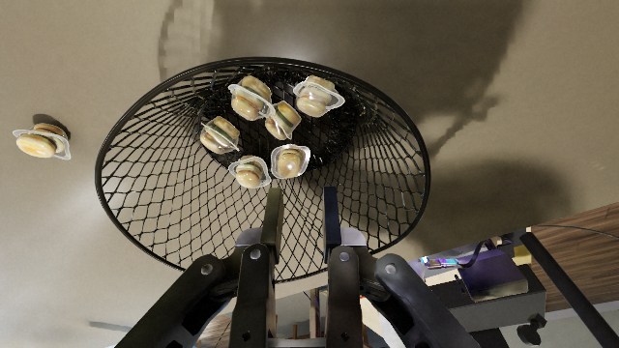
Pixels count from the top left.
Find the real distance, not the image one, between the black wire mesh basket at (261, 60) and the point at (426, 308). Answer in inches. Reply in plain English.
Measured point to point, the black wire mesh basket at (261, 60) and the point at (426, 308) are 4.3 in apart.
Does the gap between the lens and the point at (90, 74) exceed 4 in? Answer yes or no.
yes
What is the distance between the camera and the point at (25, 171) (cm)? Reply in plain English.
From the lens, the point at (25, 171) is about 26.7 cm away.
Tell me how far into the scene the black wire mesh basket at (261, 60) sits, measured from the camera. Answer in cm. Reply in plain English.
Along the camera's viewing axis, the black wire mesh basket at (261, 60) is 9.0 cm out.
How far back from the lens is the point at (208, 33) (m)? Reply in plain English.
Relative to the camera, the point at (208, 33) sits at a depth of 0.179 m.
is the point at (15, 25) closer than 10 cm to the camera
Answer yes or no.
no
